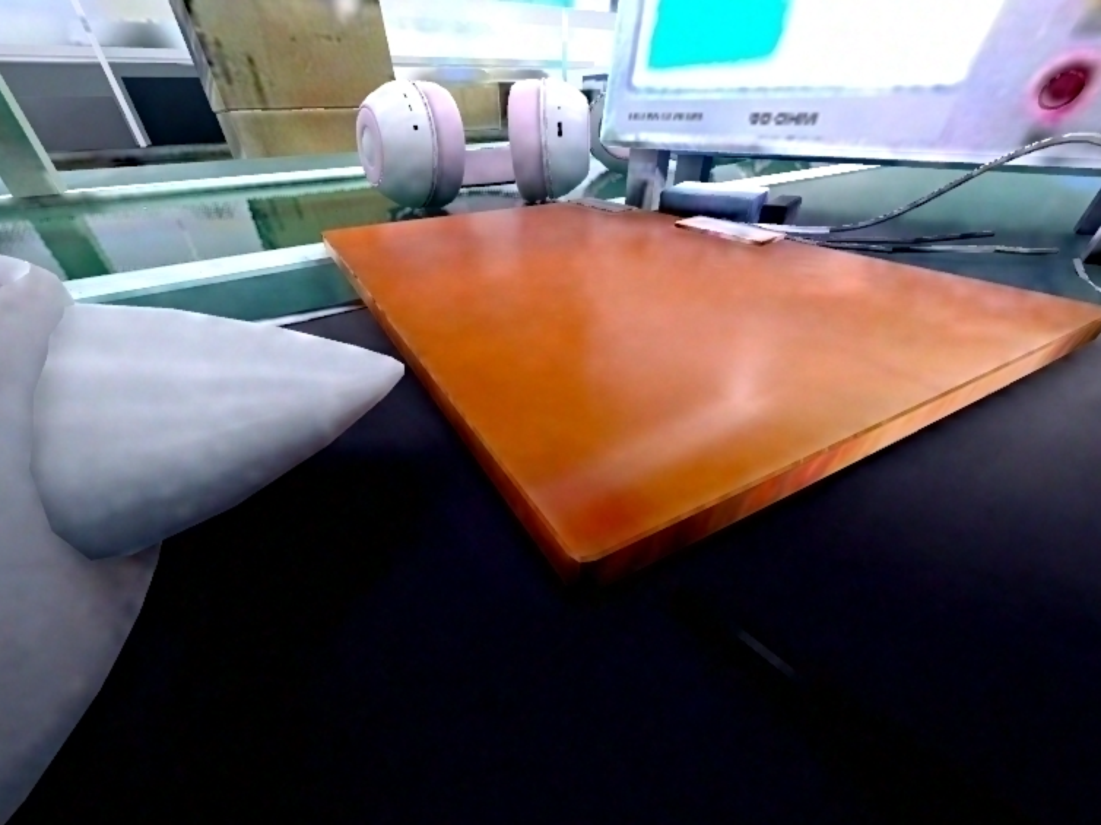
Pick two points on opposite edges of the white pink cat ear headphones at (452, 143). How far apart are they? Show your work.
Real size ≈ 18.2 cm
Endpoints: (357, 144), (589, 142)
Apparent size = √((589 − 357)² + (144 − 142)²) = 232 px
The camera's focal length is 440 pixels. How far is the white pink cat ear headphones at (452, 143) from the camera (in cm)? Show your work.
Depth = focal length × real size ÷ apparent size = 440 × 18.2 ÷ 232 = 34.5 cm
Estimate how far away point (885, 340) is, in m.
0.114
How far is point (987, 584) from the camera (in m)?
0.067
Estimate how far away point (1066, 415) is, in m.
0.101
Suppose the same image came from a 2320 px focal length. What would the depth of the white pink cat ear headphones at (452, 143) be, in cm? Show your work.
Depth = focal length × real size ÷ apparent size = 2320 × 18.2 ÷ 232 = 182.0 cm
